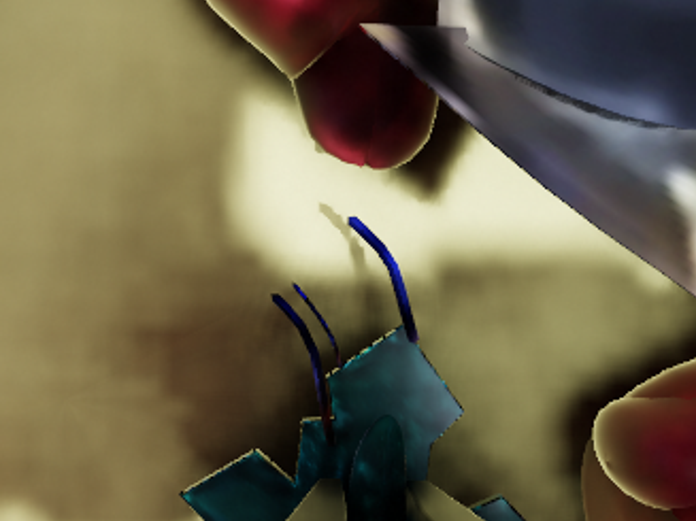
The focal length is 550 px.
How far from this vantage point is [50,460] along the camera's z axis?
0.112m

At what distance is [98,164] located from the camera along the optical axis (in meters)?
0.112

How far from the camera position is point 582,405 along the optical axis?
12.0 cm

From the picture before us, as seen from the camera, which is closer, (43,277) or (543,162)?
(543,162)

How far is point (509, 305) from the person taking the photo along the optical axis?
0.389ft

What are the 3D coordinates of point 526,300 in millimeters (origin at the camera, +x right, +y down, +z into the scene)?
(36, 9, 119)

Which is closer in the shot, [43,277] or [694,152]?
[694,152]

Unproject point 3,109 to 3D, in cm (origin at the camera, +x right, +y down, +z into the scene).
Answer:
(-7.3, -3.2, 11.0)

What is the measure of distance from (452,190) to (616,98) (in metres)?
0.057

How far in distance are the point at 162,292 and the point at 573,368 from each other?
3.46 inches

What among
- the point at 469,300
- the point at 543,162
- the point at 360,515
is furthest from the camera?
the point at 469,300

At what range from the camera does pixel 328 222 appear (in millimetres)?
115

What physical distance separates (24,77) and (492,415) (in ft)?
0.400

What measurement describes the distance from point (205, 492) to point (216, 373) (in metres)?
0.025

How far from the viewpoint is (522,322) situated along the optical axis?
0.119m

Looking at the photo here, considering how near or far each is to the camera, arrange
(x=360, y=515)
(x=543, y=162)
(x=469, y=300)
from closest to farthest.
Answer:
(x=543, y=162) → (x=360, y=515) → (x=469, y=300)

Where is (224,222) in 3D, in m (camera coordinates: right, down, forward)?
(-0.027, -0.008, 0.114)

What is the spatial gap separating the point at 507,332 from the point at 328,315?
3.7 centimetres

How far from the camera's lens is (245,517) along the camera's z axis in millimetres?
102

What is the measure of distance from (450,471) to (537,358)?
0.099 feet

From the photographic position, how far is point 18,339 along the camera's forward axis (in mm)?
111

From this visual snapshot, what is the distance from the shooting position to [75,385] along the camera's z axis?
112mm

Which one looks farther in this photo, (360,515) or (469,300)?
(469,300)
